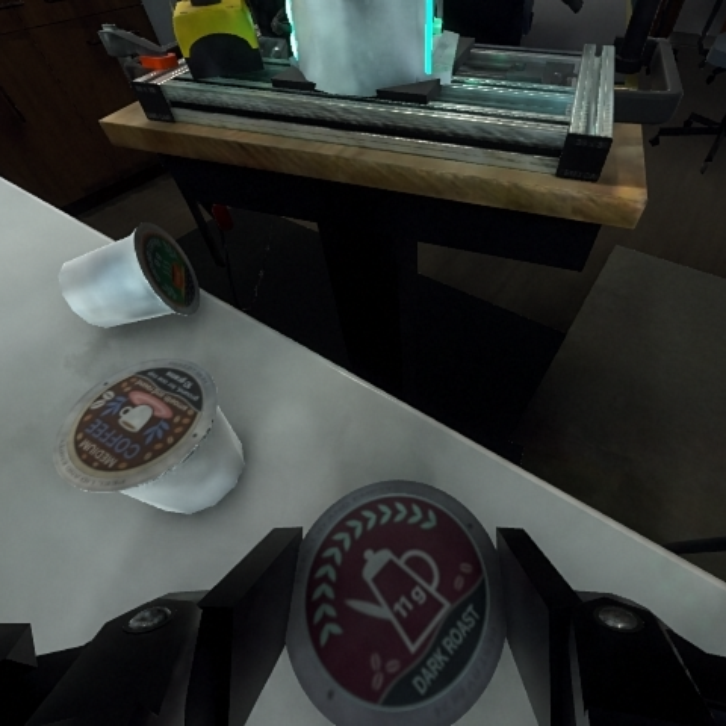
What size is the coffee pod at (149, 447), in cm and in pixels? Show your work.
True size ~ 4.9 cm
Endpoints: (137, 498), (172, 358)
Size in the image = sqrt((172 - 137)**2 + (498 - 358)**2) = 144 px
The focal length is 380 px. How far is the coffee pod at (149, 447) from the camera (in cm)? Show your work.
Depth = focal length * true size / size in the image = 380 * 4.9 / 144 = 12.9 cm
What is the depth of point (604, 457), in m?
1.077
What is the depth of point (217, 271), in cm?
159.3
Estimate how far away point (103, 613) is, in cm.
13.3
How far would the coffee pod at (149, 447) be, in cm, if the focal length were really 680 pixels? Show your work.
Depth = focal length * true size / size in the image = 680 * 4.9 / 144 = 23.1 cm
